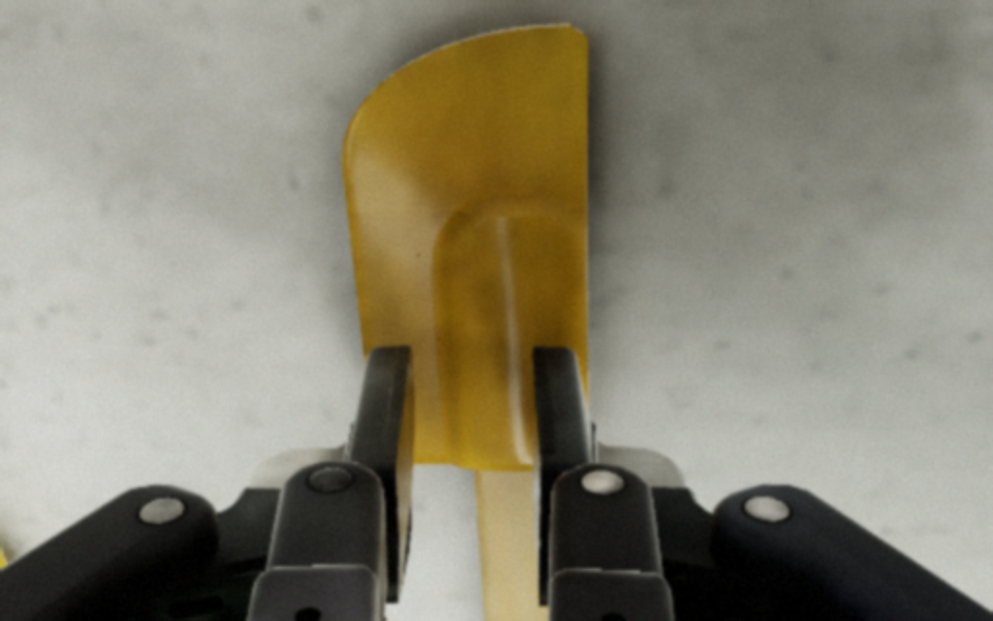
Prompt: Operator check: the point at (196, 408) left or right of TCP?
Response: Going by the photo, left.

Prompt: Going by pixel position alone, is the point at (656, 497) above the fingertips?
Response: Nope.

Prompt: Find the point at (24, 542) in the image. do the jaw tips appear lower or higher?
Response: In the image, the jaw tips appear higher than the point at (24, 542).

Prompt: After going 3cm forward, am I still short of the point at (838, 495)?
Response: nope

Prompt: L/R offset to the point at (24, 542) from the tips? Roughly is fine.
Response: 8cm to the left, roughly.

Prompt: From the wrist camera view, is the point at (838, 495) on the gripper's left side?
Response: nope

